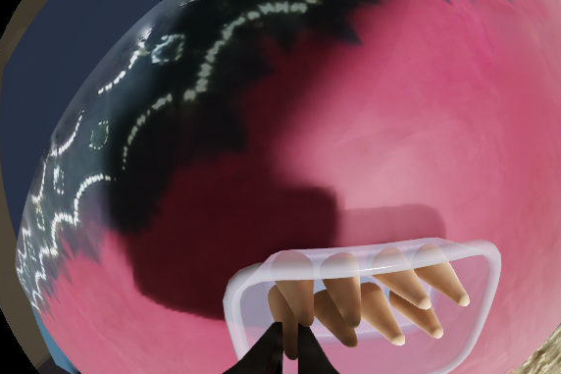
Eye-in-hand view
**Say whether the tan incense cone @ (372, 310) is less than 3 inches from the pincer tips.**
yes

